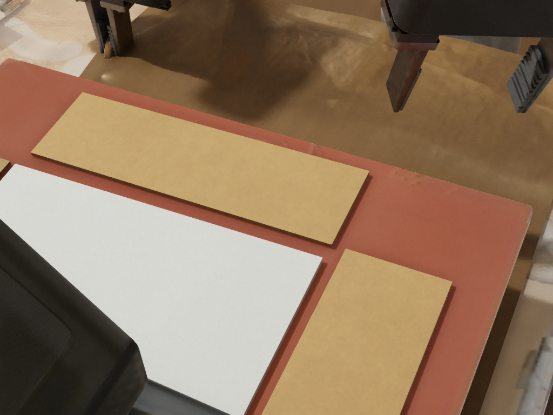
- The brown strip at pixel [202, 179] is further than point [251, 356] by how much?
A. 181 mm
B. 739 mm
C. 89 mm
D. 365 mm
- C.
- Which of point [219, 256] and point [186, 115] is the camera farther from?
A. point [186, 115]
B. point [219, 256]
- A.
- whether point [297, 98] is farther from the viewer than point [542, 226]
A. Yes
B. No
- A.
- Range to point [397, 315]?
A. 1698 mm
B. 257 mm
C. 904 mm
D. 482 mm
- D.
- please estimate depth for point [494, 122]
A. 731 mm
B. 3055 mm
C. 1494 mm
D. 6246 mm
- A.
- What is the distance between point [397, 315] and the brown strip at pixel [202, 179], measured point to point?
A. 156 mm
B. 292 mm
C. 83 mm
D. 548 mm
- A.
